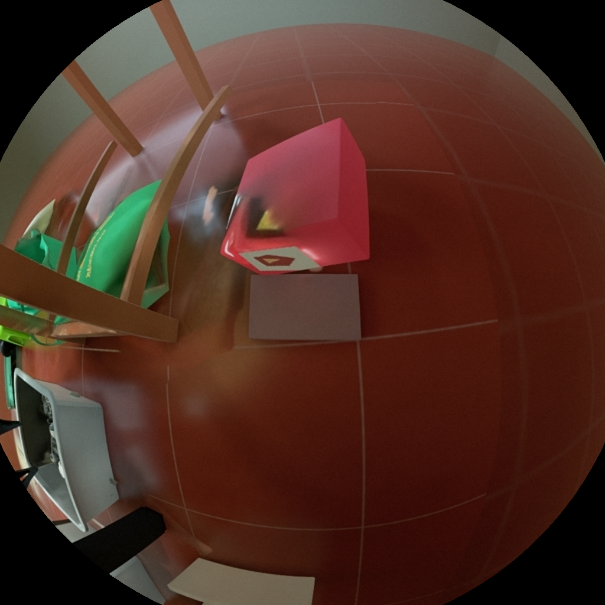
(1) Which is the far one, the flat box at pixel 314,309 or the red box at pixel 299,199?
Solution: flat box
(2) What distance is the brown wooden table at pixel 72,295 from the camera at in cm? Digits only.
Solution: 14.4
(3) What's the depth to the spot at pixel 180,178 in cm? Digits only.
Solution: 32.1
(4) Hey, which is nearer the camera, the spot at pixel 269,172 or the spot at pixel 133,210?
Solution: spot at pixel 269,172
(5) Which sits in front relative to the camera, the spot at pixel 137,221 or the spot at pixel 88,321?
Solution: spot at pixel 88,321
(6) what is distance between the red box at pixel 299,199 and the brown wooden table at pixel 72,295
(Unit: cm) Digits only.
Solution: 25.0
